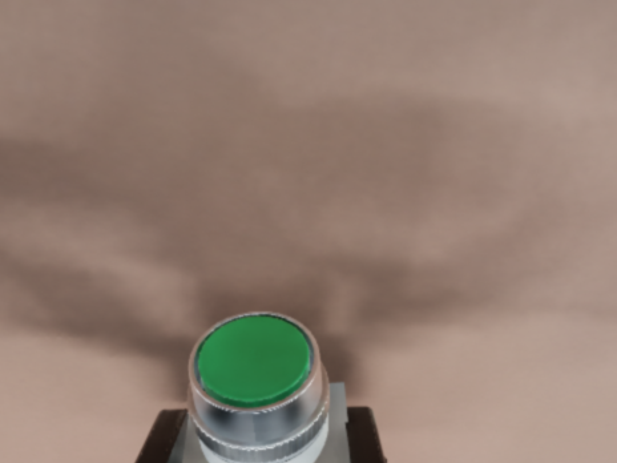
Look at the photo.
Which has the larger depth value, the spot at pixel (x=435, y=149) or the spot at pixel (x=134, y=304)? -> The spot at pixel (x=134, y=304)
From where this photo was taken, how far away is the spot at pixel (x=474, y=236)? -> 5.6 inches
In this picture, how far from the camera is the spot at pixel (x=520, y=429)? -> 7.4 inches
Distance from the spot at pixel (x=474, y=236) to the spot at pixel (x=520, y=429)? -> 3.0 inches
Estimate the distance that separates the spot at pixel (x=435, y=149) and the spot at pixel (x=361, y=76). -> 0.9 inches
